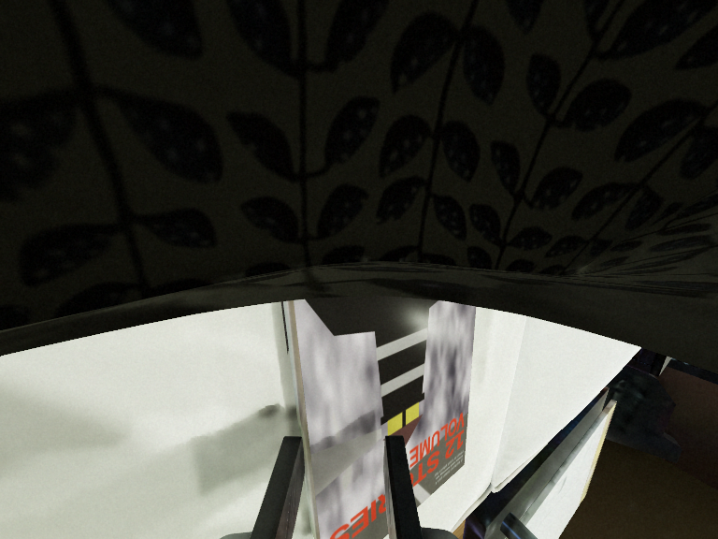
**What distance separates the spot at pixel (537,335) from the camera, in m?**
The depth is 0.291 m.

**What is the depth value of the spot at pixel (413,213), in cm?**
Its depth is about 8.1 cm.

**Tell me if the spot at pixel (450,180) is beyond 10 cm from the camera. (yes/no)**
no

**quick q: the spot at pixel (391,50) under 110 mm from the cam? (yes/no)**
yes

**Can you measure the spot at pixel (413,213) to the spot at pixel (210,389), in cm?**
About 10.2 cm.

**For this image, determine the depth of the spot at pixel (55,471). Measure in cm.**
About 7.5 cm.

